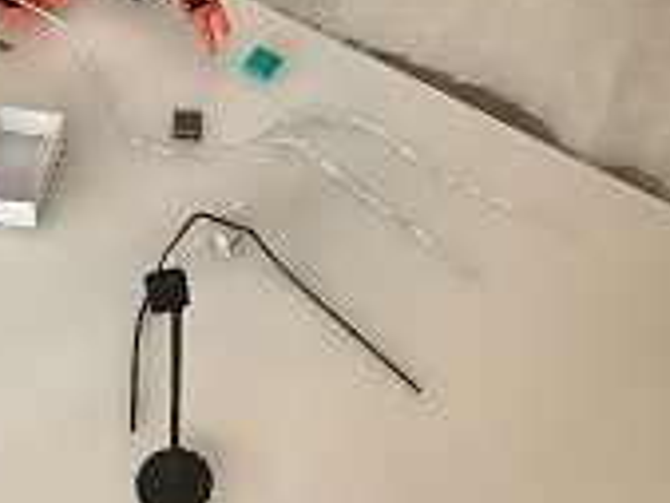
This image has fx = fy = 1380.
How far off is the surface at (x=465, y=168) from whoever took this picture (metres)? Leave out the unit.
2.00
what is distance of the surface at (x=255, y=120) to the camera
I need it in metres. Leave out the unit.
2.01
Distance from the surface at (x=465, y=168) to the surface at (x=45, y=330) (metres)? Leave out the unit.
0.64
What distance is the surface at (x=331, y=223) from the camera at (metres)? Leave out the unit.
1.91
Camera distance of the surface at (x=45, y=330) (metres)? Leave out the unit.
1.77
